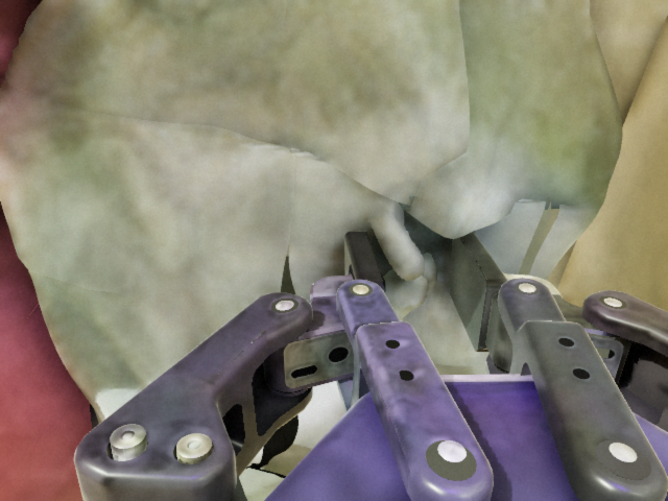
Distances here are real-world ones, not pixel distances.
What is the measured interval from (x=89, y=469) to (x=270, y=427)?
4.7 cm

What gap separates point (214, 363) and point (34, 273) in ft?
0.406

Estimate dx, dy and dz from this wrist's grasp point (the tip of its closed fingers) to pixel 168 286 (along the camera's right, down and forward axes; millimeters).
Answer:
(-78, 10, 2)

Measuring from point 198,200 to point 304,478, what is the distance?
0.103 meters

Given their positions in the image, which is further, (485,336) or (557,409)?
(485,336)

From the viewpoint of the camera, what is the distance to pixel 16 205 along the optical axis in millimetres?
176

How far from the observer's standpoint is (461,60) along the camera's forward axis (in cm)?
14.5

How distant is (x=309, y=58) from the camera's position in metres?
0.154

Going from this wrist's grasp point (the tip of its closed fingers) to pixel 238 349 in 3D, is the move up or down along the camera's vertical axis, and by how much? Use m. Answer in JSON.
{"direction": "down", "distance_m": 0.017}

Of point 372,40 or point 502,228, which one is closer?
point 372,40

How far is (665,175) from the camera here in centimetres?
19.6

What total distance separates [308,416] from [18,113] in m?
0.134

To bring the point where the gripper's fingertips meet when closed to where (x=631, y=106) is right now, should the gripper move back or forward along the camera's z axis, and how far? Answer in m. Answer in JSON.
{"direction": "forward", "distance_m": 0.046}

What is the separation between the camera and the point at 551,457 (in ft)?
0.267

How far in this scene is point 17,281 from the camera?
8.09 inches

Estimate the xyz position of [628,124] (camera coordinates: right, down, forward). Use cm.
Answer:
(12.3, -5.2, 21.9)

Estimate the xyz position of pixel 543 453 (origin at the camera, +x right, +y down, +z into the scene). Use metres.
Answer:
(0.033, 0.032, 0.082)

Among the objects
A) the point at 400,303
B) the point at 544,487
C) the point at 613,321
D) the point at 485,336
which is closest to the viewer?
the point at 544,487

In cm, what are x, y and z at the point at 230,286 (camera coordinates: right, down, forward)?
(-3.3, 1.1, 16.6)

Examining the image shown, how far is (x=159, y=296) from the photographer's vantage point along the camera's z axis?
176 mm

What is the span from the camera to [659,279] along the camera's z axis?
0.644ft

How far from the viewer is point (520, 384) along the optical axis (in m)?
0.097

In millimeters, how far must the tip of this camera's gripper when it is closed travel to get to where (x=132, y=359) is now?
103

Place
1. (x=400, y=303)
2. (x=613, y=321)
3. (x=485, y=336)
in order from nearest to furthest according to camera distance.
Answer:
(x=613, y=321) → (x=485, y=336) → (x=400, y=303)

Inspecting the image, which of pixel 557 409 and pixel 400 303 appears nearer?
pixel 557 409

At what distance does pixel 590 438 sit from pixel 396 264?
0.290ft

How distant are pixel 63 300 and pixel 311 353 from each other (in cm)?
11.6
